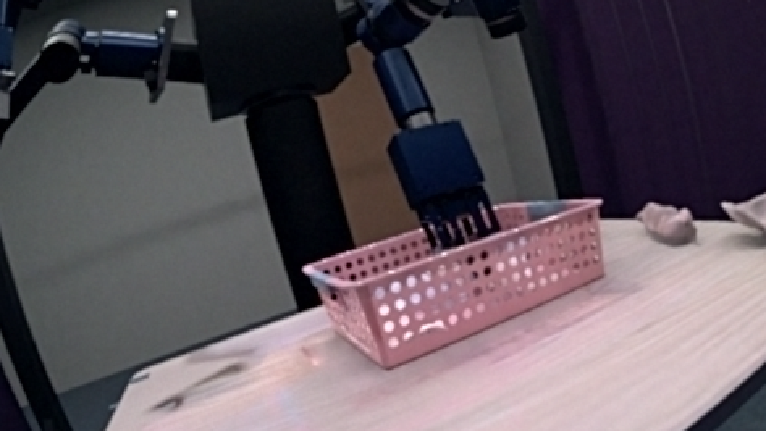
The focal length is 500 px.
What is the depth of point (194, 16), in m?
0.781
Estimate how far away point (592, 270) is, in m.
0.527
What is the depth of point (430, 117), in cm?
54.1
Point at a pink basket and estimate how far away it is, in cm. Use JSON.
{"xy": [500, 305], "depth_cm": 47.5}
